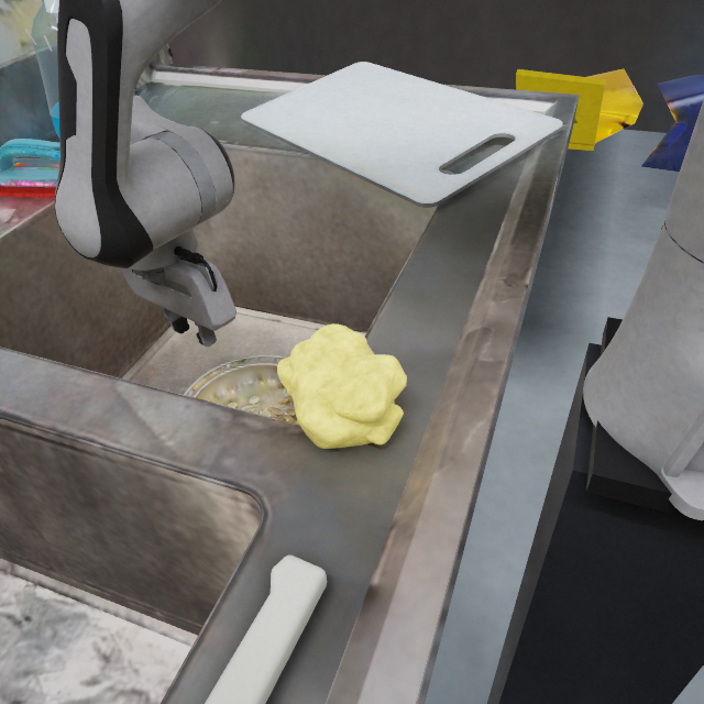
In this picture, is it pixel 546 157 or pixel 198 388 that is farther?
pixel 198 388

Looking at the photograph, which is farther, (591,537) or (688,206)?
(591,537)

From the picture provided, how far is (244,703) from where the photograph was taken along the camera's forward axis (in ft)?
0.94

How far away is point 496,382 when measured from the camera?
0.45 meters

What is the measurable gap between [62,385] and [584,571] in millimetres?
439

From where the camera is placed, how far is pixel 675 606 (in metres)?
0.46

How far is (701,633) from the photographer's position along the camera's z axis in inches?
18.53

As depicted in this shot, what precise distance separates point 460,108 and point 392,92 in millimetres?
122

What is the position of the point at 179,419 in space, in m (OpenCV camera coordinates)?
(-0.129, 0.051, 0.455)

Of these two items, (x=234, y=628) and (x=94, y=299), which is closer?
(x=234, y=628)

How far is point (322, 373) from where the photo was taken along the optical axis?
0.44m

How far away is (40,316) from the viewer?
752 millimetres

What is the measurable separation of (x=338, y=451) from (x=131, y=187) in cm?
30.4

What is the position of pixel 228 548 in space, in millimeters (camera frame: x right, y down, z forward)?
(-94, 150, 464)

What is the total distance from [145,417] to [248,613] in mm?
181

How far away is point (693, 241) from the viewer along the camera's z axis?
32.1 cm

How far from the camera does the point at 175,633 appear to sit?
24.36 inches
